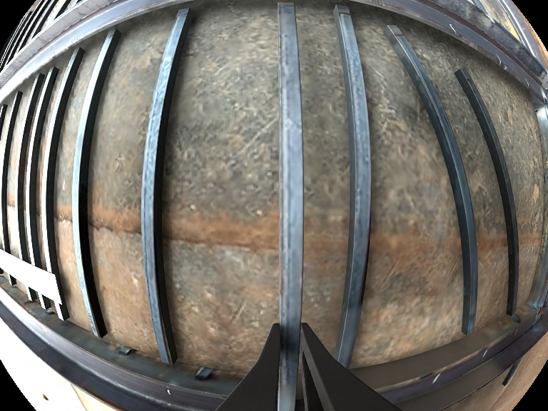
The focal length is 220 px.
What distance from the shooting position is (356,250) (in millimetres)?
123

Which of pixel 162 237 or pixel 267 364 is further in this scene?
pixel 162 237

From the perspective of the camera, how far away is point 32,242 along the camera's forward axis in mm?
128

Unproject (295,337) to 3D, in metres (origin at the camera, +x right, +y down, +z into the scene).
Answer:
(0.011, 0.067, 0.096)

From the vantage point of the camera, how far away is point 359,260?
0.123 metres

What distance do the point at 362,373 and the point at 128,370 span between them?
0.627ft

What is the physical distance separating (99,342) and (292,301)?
198 millimetres

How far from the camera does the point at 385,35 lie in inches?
4.95

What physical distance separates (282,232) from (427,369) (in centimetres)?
18.0

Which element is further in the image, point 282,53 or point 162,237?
point 162,237

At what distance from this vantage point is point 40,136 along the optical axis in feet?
0.429

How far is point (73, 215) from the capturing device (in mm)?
125

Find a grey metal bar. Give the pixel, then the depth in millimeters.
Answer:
(288, 165), 97 millimeters

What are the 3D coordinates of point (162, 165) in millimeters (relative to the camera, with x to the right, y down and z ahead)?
(-75, -27, 131)

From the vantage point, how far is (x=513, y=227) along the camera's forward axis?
121 mm

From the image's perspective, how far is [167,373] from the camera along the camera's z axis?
121mm
